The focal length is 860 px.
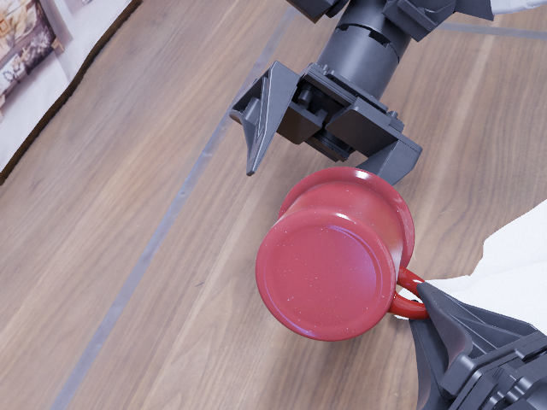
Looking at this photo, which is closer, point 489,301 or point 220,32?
point 489,301

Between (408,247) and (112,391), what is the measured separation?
0.34 meters

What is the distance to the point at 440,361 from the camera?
0.49 metres

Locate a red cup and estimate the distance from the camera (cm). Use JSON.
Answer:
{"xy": [331, 258], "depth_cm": 49.2}

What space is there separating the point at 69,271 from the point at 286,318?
1.365ft

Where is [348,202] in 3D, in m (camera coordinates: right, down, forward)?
(0.044, -0.002, 0.503)

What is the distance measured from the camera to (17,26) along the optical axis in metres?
0.95

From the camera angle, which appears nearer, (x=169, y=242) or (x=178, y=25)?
(x=169, y=242)

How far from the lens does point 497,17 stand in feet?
3.43

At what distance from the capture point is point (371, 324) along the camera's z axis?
1.631ft

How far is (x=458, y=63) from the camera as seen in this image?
99.8 centimetres

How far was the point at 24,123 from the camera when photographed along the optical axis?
0.98m

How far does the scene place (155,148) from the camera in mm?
975

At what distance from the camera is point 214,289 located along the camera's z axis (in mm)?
821

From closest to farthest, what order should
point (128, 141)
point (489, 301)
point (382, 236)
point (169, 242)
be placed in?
point (382, 236)
point (489, 301)
point (169, 242)
point (128, 141)

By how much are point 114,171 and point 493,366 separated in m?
0.61

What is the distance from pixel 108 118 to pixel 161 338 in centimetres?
34.0

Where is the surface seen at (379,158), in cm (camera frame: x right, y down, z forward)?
(7.5, -3.3, 60.8)
